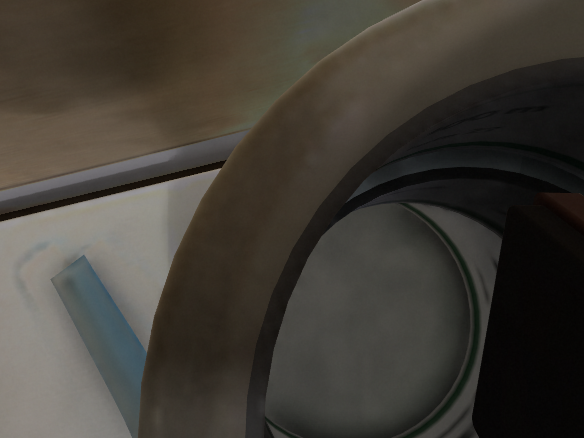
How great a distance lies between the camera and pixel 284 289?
0.224ft

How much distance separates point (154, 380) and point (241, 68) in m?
0.092

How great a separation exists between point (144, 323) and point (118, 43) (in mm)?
116

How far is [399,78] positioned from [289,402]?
6.08 inches

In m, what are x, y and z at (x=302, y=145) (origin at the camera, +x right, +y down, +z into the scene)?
(0.001, -0.008, 0.069)

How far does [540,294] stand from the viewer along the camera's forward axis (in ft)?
0.180

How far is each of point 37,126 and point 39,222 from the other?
6.8 cm

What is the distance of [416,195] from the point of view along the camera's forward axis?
5.84 inches

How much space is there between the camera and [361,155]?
0.229ft

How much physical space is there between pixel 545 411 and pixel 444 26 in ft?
0.137

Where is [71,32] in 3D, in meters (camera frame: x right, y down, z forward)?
(-0.037, -0.031, 0.100)

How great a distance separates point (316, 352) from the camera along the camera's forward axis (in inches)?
8.16

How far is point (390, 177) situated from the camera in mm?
118

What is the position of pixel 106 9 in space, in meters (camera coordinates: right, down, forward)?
(-0.030, -0.033, 0.096)

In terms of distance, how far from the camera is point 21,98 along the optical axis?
0.123 meters

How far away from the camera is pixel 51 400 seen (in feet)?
0.653

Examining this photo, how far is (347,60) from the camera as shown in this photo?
0.071 meters
